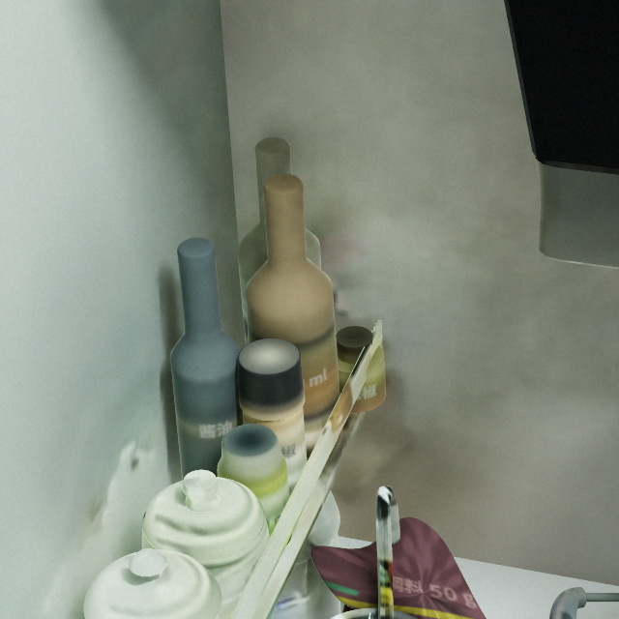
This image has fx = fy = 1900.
pixel (393, 508) distance from lens ... 5 feet
pixel (382, 381) camera range ... 5 feet
pixel (277, 257) z distance from camera ... 4 feet
viewer distance to pixel (310, 387) ... 5 feet
depth to pixel (199, 490) ... 4 feet
